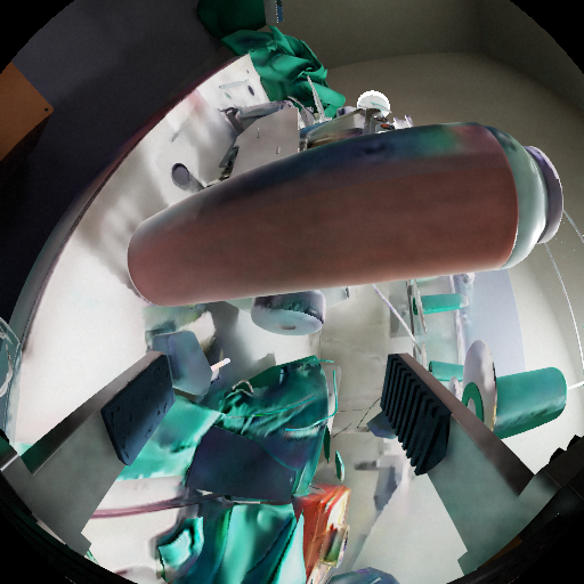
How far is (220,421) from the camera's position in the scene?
0.763 ft

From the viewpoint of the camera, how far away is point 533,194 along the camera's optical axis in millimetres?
68

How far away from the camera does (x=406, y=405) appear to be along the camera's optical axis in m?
0.071

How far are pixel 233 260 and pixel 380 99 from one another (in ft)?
1.202

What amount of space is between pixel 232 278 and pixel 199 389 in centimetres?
12.6

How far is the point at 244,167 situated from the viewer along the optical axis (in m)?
0.277

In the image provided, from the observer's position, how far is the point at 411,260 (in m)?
0.105

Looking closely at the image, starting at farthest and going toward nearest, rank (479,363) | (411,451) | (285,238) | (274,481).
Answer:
(274,481) > (479,363) > (285,238) > (411,451)

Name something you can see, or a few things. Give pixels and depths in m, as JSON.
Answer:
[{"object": "thread stand", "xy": [486, 376], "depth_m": 0.162}, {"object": "dark flat panel", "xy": [257, 470], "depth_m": 0.242}, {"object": "reddish-brown bottle", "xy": [461, 176], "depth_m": 0.078}]

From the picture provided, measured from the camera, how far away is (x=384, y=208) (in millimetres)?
94

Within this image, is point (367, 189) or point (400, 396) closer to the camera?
point (400, 396)

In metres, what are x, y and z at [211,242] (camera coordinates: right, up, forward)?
(-0.044, 0.027, 0.129)

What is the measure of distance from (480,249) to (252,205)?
0.110 m

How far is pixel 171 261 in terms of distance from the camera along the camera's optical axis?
0.145 metres

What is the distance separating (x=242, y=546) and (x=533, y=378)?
335mm

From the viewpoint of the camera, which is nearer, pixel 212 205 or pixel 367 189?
pixel 367 189

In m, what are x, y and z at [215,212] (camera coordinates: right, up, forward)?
(-0.042, 0.043, 0.127)

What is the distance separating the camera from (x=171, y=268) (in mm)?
148
